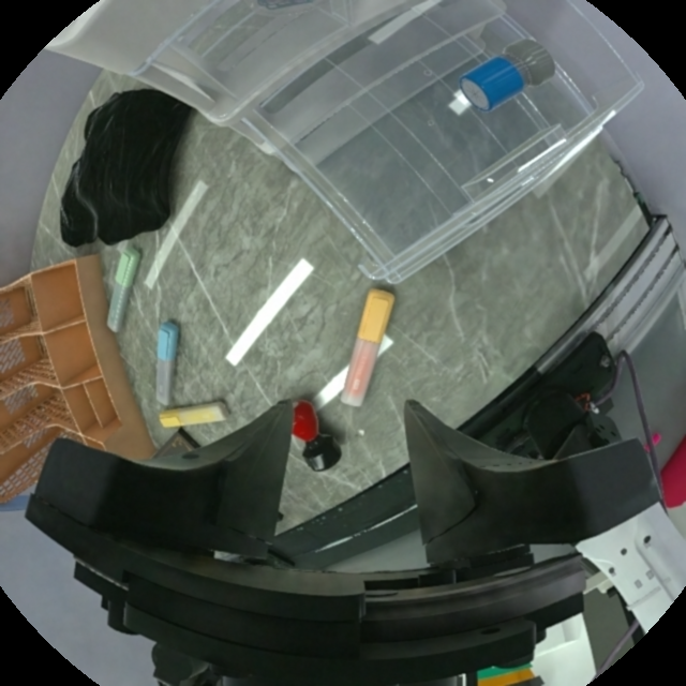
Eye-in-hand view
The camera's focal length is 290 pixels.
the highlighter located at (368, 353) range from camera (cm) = 26
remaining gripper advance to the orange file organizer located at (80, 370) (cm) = 9
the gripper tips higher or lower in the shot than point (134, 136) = lower
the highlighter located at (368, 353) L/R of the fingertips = right
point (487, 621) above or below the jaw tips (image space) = below
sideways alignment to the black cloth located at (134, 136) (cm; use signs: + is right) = -23
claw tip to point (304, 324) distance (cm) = 15
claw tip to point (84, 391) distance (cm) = 43
